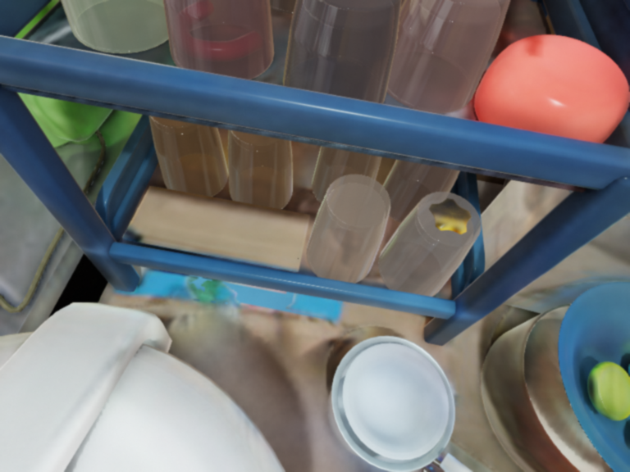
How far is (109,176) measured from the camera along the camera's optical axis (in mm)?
357

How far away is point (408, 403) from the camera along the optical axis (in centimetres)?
32.6

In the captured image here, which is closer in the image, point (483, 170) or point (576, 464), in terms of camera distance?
point (483, 170)

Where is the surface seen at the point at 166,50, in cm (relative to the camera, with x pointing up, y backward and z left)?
(11.9, -24.1, 9.5)

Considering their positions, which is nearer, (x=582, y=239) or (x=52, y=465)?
(x=52, y=465)

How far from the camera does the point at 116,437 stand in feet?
0.478

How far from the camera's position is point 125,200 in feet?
1.255

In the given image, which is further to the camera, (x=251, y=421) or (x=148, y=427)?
(x=251, y=421)

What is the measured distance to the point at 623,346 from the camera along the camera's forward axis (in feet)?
1.183

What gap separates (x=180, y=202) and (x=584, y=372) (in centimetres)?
41.8

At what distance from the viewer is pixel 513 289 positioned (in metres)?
0.298

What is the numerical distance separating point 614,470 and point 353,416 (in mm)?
189

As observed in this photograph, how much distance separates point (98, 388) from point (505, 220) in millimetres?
404

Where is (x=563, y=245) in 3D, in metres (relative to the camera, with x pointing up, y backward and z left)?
(-0.006, -0.243, -0.161)

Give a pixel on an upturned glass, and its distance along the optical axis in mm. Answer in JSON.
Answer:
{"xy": [358, 220], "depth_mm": 303}

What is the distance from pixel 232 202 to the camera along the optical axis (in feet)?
1.292

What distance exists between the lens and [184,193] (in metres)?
0.394

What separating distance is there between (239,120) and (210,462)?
0.159 metres
